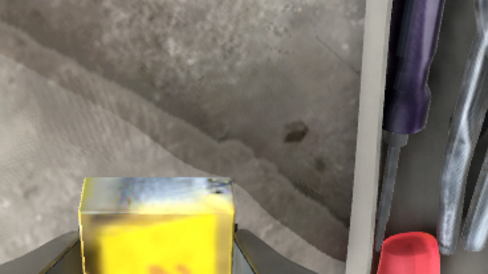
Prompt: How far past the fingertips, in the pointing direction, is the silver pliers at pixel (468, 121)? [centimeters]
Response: Approximately 10 cm

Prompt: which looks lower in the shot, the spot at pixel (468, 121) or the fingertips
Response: The fingertips

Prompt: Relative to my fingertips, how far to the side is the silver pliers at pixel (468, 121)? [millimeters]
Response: 116 mm to the right

